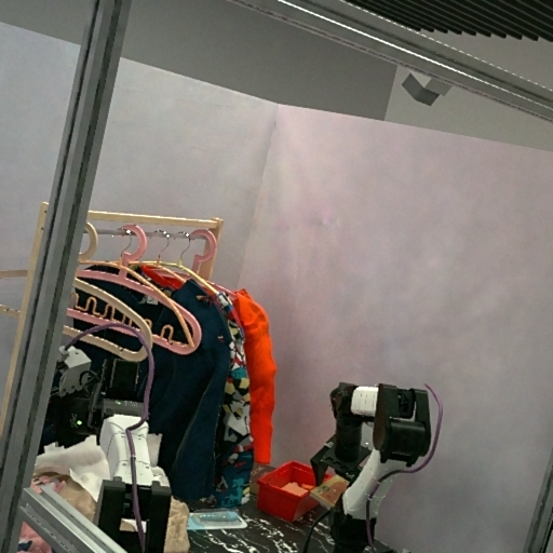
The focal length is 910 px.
Query: Using depth, how far is the wooden clothes rack located at x=204, y=270 from the beige hanger located at x=147, y=337?
Result: 1.7 ft.
Query: What depth does the camera see the beige hanger located at x=147, y=337 at?
Result: 5.8 ft.
Query: I want to know how far the wooden clothes rack located at x=204, y=270 is from the camera.
Result: 7.4 ft.
Query: What's the distance to the spot at x=529, y=340 from the camera position?
Result: 6.0 ft.
